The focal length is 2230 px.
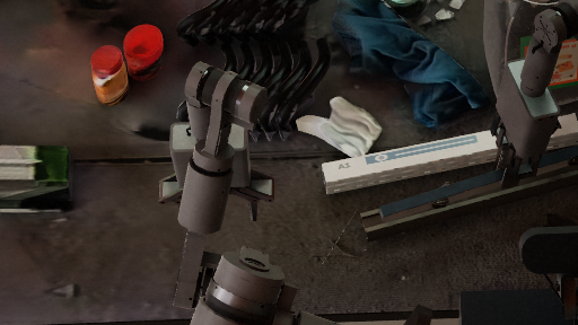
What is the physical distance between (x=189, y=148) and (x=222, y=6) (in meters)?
0.490

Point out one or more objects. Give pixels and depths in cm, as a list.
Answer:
- long blue strip (420, 204): 307.4 cm
- long white bar (341, 176): 313.8 cm
- white rag (360, 130): 321.2 cm
- blue cloth (400, 52): 323.8 cm
- red container (140, 52): 325.3 cm
- amber bottle (119, 89): 324.5 cm

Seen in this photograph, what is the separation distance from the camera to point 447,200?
308.2 centimetres

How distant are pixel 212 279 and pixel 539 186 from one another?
799 mm

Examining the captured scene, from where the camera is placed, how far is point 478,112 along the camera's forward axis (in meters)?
3.220

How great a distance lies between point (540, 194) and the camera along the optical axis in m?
3.155

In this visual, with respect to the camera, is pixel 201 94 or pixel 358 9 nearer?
pixel 201 94

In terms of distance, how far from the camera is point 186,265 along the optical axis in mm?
2815

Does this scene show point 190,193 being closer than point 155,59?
Yes

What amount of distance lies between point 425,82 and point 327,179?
0.720 feet

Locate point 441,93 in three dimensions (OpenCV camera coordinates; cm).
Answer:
(22.0, -10.0, 320.7)

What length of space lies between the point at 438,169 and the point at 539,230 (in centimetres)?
85.6

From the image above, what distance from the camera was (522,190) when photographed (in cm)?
313.0

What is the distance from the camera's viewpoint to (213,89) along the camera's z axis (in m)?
2.690

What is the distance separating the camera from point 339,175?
3139 mm

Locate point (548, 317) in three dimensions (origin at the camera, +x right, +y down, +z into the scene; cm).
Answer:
(28.4, 17.0, 244.4)

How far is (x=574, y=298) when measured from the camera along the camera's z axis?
90.89 inches

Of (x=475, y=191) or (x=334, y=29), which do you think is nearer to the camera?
(x=475, y=191)
